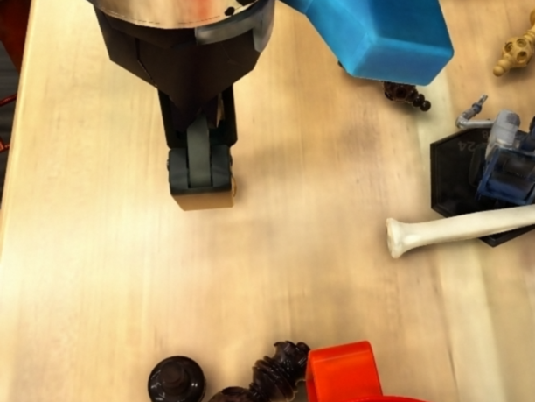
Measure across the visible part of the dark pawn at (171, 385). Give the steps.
Physical size ≈ 3.0 cm
Edge pixels: (147, 385), (206, 385)
Size in pixels = 206 − 147 = 59 px
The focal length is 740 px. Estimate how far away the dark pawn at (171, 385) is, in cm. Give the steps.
Distance from the camera = focal length × physical size ÷ size in pixels = 740 × 3.0 ÷ 59 = 37.6 cm
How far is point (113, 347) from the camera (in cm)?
40.9
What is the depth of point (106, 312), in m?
0.418
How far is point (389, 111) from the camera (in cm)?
50.0
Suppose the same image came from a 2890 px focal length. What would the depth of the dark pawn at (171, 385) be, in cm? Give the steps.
Distance from the camera = focal length × physical size ÷ size in pixels = 2890 × 3.0 ÷ 59 = 146.9 cm
